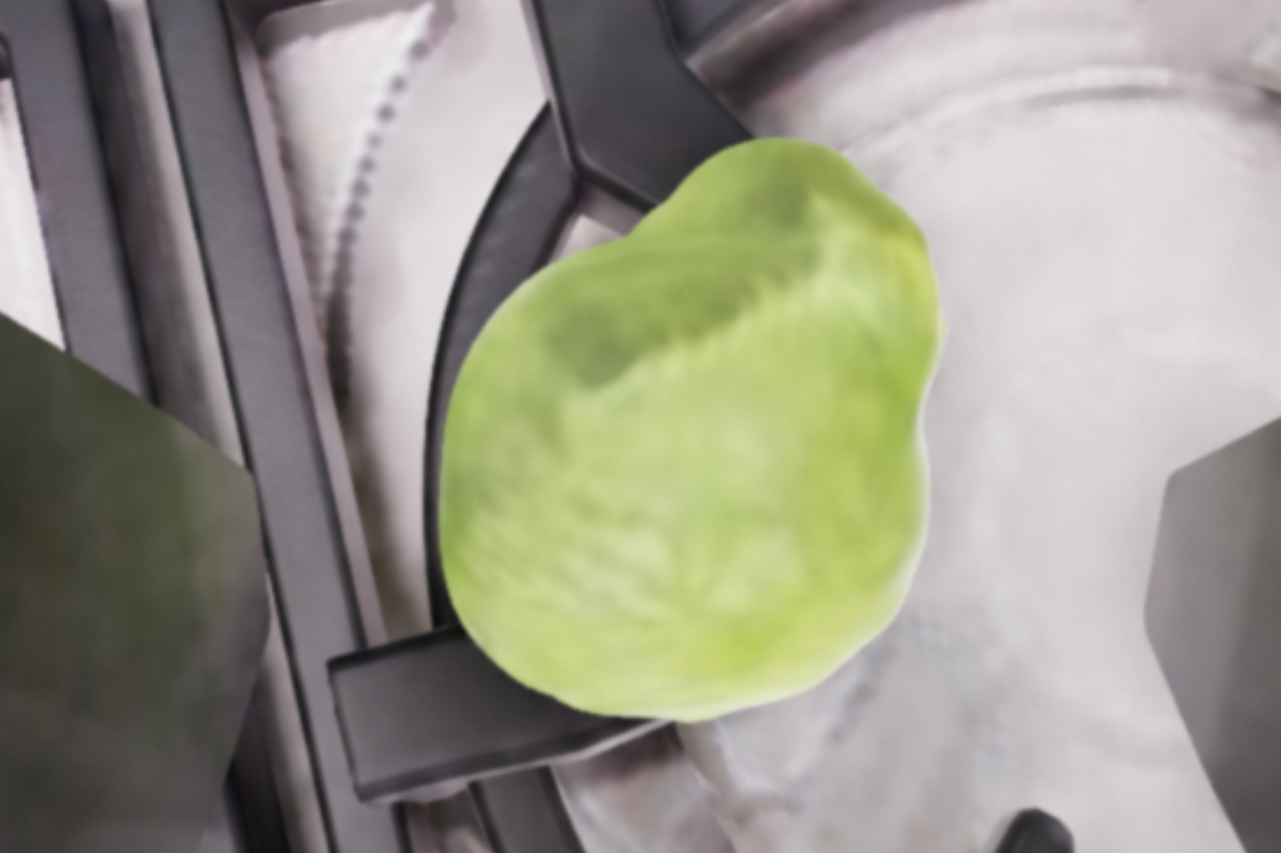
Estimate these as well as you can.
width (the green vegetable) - 1.1 in.
